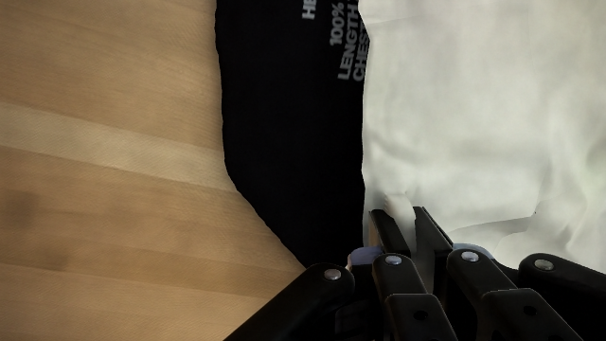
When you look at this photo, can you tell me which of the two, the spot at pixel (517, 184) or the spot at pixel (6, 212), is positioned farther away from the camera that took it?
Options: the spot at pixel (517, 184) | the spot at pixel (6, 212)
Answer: the spot at pixel (6, 212)
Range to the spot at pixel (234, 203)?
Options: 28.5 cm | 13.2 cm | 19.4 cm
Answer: 28.5 cm
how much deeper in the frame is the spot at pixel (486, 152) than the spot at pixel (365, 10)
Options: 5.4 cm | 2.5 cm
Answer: 2.5 cm
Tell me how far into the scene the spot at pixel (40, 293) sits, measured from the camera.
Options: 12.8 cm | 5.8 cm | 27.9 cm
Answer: 27.9 cm
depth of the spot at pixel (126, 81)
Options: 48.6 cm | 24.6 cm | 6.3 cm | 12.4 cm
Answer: 24.6 cm
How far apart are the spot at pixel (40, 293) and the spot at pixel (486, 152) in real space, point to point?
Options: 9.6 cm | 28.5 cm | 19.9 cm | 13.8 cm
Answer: 28.5 cm
